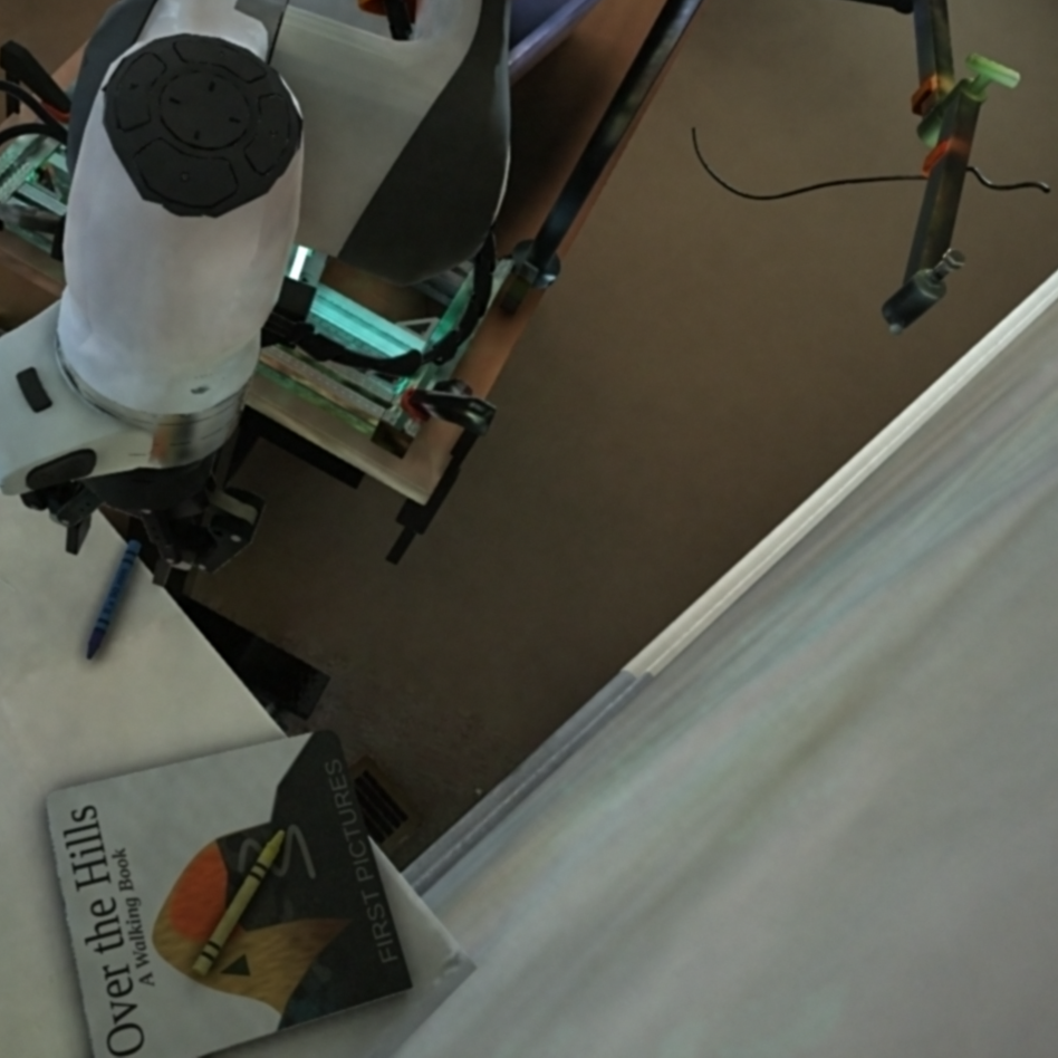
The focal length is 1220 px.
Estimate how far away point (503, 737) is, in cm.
199.7
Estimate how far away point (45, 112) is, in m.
0.583
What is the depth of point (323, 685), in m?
1.843
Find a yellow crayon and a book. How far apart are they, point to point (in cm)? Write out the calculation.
Yellow crayon: pixel (253, 877), depth ≈ 70.1 cm
Book: pixel (137, 959), depth ≈ 67.2 cm
Gap in the image plane ≈ 7.2 cm
Depth gap = 70.1 - 67.2 = 2.9 cm
Distance = sqrt(gap in the image plane^2 + depth gap^2) = sqrt(7.2^2 + 2.9^2) = 7.8 cm
